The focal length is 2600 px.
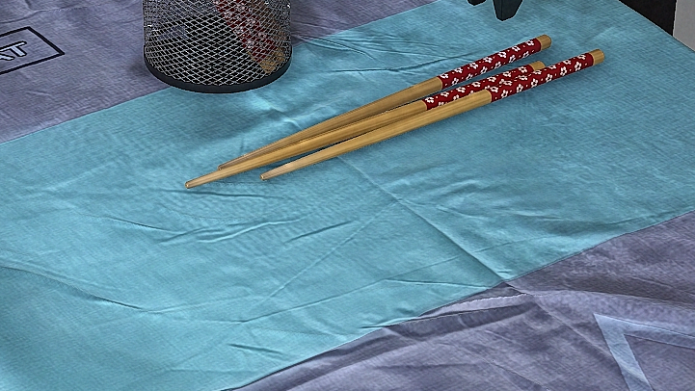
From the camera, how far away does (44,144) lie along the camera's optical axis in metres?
1.409

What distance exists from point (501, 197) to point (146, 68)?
0.236 meters

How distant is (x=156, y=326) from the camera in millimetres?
1264

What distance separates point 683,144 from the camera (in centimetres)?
142.5

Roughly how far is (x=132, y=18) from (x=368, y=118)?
0.186 m

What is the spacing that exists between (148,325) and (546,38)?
35.7cm

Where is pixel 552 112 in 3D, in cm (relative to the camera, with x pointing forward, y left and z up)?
(144.9, -11.4, 4.6)

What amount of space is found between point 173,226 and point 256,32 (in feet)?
0.570

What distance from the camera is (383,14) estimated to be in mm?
1545

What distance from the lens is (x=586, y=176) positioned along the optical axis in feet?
4.569

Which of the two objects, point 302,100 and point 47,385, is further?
point 302,100

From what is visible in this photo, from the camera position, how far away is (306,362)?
1239 mm

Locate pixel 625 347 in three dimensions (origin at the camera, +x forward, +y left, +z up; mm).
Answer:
(1259, -134, -73)

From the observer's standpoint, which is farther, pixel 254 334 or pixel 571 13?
pixel 571 13

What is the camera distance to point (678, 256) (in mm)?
1327

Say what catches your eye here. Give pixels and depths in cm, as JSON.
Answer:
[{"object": "black mesh cup", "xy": [210, 68], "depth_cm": 147.8}, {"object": "wooden chopstick", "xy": [497, 59], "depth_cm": 148.5}]

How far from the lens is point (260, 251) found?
132.3cm

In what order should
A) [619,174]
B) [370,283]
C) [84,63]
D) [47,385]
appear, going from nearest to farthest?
[47,385]
[370,283]
[619,174]
[84,63]
